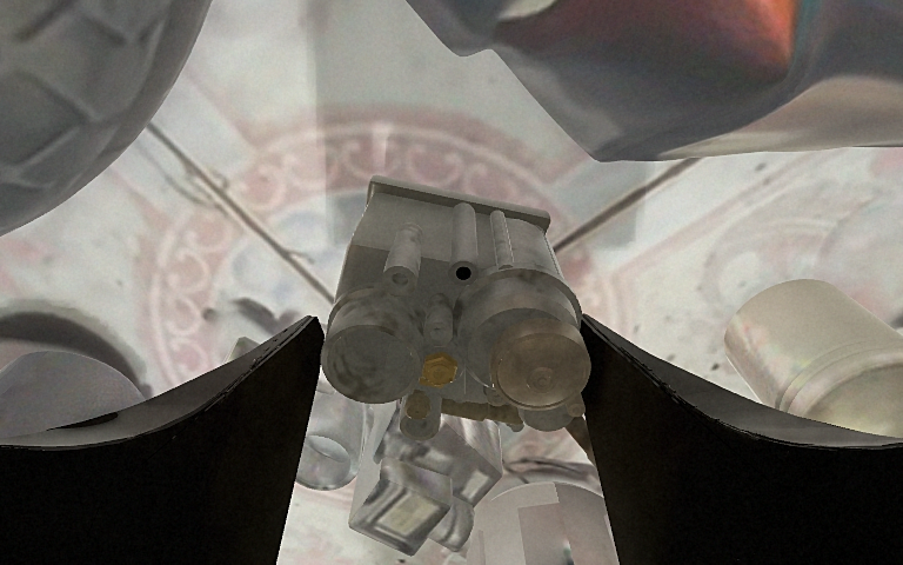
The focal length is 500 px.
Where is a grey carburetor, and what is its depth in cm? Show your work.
Pixel: (403, 284)
Edges: (335, 294), (586, 347)
Size in the image = sqrt((586 - 335)^2 + (347 - 294)^2) = 257 px
Actual size ≈ 6.9 cm
Distance = focal length * actual size / size in the image = 500 * 6.9 / 257 = 13.4 cm
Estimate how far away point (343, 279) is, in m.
0.140
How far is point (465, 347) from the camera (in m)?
0.133
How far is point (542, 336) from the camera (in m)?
0.123
